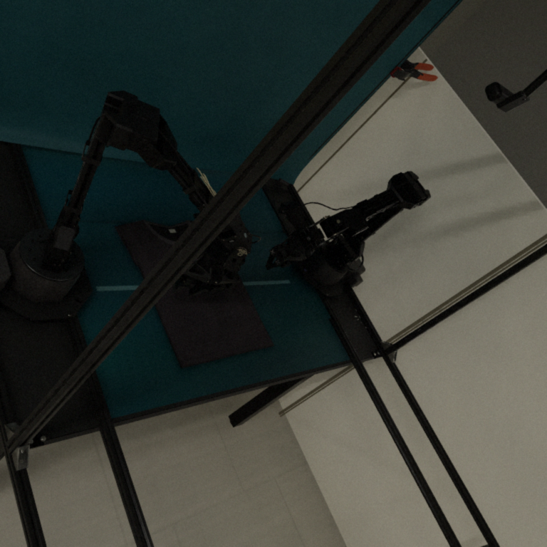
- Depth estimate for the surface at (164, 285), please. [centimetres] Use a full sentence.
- The range from the camera to the surface at (164, 285) is 56.9 cm.
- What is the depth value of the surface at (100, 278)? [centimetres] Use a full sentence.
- The z-distance from the camera to the surface at (100, 278) is 117.4 cm.
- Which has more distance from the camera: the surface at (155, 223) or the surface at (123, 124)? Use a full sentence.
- Of the surface at (123, 124) and the surface at (155, 223), the camera is farther from the surface at (155, 223).
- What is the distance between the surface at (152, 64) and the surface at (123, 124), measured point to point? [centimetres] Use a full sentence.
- A straight line from the surface at (152, 64) to the surface at (123, 124) would be 56.5 cm long.
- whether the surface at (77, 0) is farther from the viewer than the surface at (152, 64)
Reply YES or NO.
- NO
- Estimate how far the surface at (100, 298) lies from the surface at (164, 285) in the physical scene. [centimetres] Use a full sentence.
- The surface at (164, 285) and the surface at (100, 298) are 63.0 cm apart.
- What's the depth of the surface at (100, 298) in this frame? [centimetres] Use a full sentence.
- The surface at (100, 298) sits 114.2 cm from the camera.
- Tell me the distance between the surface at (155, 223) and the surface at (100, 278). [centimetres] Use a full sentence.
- As the crow flies, the surface at (155, 223) to the surface at (100, 278) is 26.5 cm.
